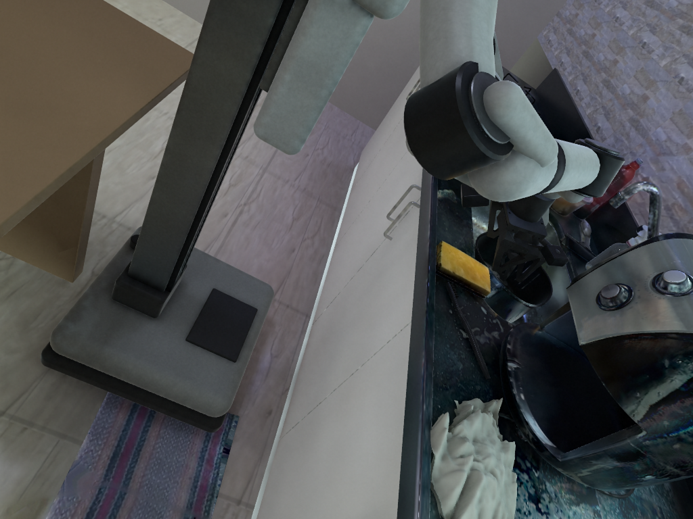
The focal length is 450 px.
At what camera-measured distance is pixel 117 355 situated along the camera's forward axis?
3.654 ft

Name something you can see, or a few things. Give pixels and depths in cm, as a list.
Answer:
- grey cloth (466, 476): 52.7 cm
- black cleaning brush (448, 285): 79.3 cm
- chrome tap (627, 194): 90.6 cm
- yellow sponge (471, 278): 82.1 cm

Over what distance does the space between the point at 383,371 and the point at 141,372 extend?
25.21 inches

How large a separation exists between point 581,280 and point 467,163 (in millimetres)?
350

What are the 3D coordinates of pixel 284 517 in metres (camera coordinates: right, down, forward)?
(-0.129, 0.541, 0.948)

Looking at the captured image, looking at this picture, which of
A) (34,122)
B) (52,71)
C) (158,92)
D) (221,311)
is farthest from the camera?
(221,311)

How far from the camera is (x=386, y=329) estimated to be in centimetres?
93.9

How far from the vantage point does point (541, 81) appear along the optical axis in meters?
2.161

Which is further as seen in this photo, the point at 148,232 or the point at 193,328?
the point at 193,328

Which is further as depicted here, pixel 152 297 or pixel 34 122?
pixel 152 297

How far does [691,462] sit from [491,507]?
0.246 m

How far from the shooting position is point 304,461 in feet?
3.276

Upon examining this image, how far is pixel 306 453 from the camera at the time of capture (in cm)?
101.5

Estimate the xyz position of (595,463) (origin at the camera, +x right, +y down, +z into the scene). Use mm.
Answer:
(321, 263, 586)

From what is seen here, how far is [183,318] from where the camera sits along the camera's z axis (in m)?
1.260

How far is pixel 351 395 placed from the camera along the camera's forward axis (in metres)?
0.939

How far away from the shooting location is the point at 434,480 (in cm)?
53.5

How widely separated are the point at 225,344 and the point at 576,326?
36.94 inches
